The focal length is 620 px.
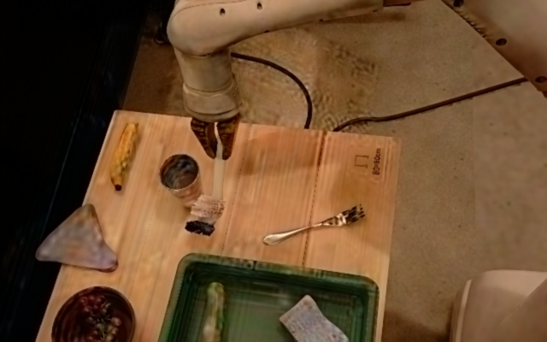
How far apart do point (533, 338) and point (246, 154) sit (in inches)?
23.90

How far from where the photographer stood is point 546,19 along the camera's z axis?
677mm

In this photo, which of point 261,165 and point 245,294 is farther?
point 261,165

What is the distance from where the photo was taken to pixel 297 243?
1127 mm

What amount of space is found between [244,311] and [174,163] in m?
0.294

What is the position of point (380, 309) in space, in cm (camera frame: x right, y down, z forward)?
(18.3, 23.6, 105.5)

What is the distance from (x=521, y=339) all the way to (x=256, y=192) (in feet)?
1.707

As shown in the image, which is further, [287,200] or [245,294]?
[287,200]

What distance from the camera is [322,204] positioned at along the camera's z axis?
3.791 ft

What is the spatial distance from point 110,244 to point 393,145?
0.570 meters

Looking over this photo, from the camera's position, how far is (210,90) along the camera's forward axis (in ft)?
3.215

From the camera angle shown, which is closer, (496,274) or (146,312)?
(146,312)

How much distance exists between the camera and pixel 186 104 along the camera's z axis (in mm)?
1020

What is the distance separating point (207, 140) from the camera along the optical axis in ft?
3.557

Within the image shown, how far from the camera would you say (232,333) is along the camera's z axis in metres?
1.061

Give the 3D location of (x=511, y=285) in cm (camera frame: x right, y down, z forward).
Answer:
(46.6, 22.3, 121.4)

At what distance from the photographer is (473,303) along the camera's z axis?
1261mm
